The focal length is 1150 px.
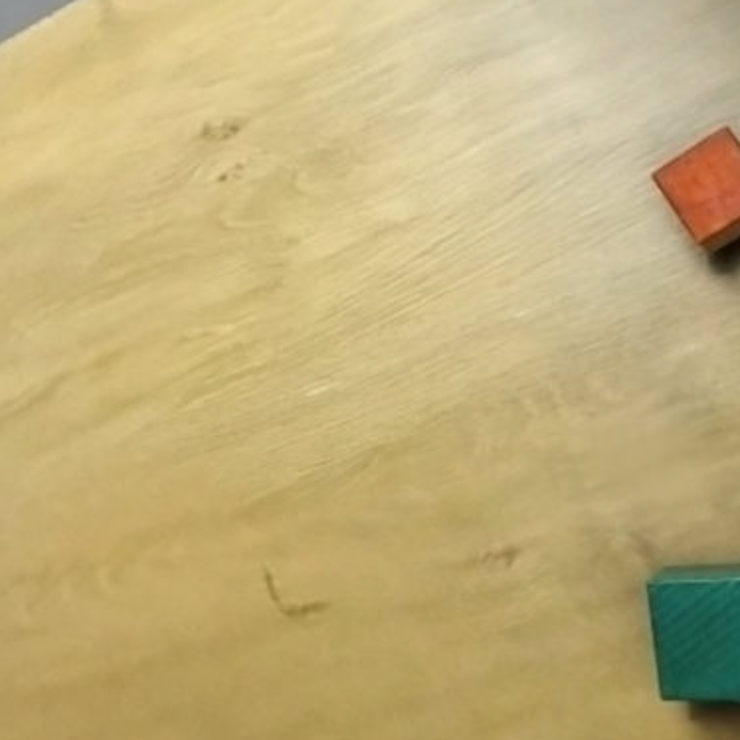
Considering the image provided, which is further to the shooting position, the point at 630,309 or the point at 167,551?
the point at 167,551

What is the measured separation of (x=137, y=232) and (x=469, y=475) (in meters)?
0.243

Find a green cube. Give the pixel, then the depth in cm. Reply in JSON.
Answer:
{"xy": [695, 659], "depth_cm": 49.3}

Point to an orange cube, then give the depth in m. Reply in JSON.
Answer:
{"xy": [719, 210], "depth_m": 0.504}

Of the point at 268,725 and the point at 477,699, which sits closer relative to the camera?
the point at 477,699

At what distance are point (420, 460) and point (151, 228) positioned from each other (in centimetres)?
21.1

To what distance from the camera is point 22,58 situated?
70.4 centimetres

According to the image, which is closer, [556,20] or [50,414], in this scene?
[556,20]

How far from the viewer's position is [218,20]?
25.62 inches

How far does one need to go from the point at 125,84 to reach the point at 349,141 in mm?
153

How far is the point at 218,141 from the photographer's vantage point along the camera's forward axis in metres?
0.648

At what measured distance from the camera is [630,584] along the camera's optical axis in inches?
21.79

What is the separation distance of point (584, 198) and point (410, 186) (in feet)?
0.303

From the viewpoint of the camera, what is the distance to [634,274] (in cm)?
55.7

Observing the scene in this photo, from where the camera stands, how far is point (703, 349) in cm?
54.4

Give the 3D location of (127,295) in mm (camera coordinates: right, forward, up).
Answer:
(-142, 668, 44)

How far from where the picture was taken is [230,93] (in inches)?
25.44

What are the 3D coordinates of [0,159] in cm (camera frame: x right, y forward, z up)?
(-23.0, 70.8, 13.2)

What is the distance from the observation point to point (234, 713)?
0.632 m
